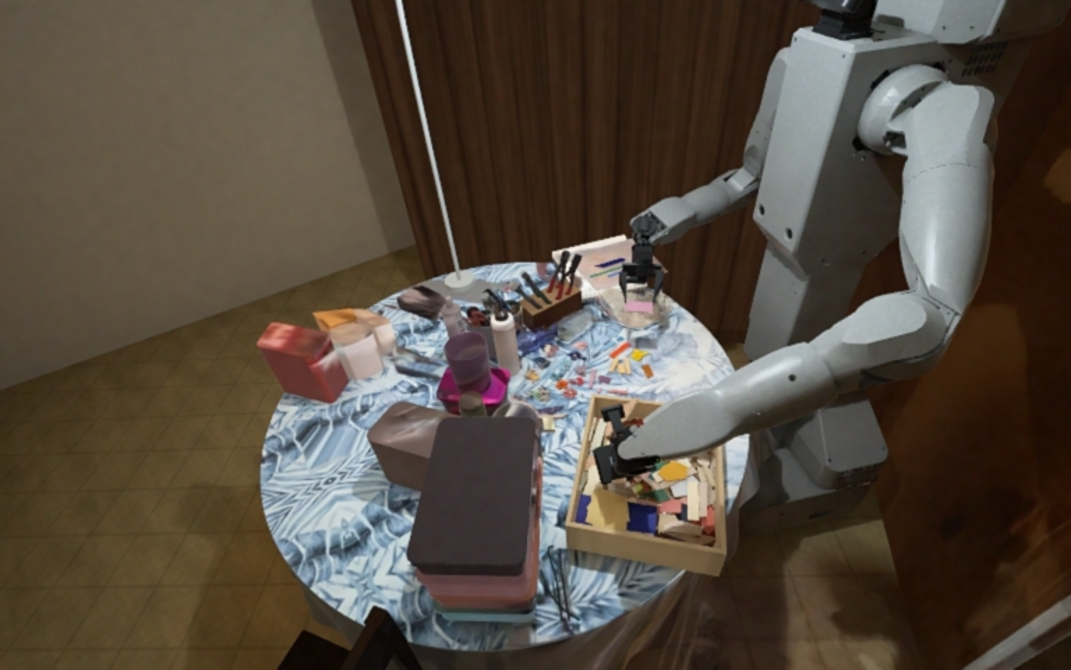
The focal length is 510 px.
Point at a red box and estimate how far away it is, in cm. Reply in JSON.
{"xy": [320, 365], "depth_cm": 127.0}
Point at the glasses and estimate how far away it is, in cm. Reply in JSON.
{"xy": [559, 559], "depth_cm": 97.1}
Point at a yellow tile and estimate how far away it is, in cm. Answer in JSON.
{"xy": [612, 504], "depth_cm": 99.7}
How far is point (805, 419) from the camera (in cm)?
165.4
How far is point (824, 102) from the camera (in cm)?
97.4
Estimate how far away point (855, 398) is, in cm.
162.4
